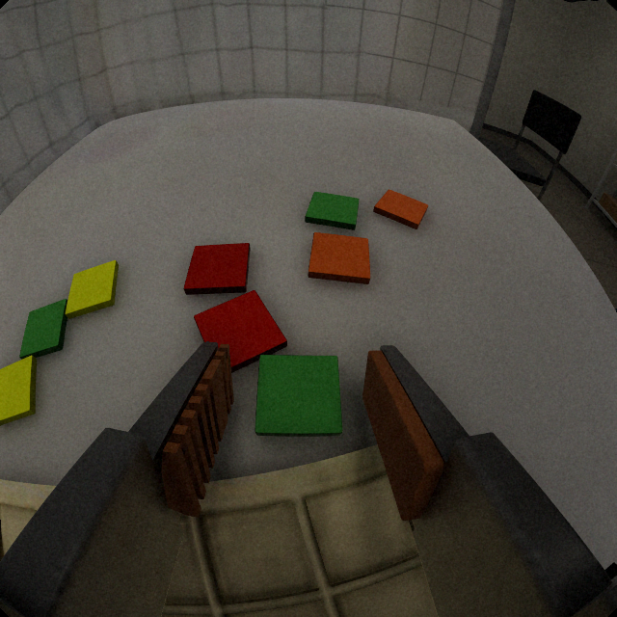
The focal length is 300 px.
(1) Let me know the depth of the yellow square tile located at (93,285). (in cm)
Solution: ~10.6 cm
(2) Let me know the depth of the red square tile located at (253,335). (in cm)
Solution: ~9.6 cm
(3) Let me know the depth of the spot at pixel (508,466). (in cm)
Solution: ~2.6 cm
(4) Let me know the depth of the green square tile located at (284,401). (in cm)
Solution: ~8.3 cm
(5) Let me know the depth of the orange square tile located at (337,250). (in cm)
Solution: ~12.3 cm
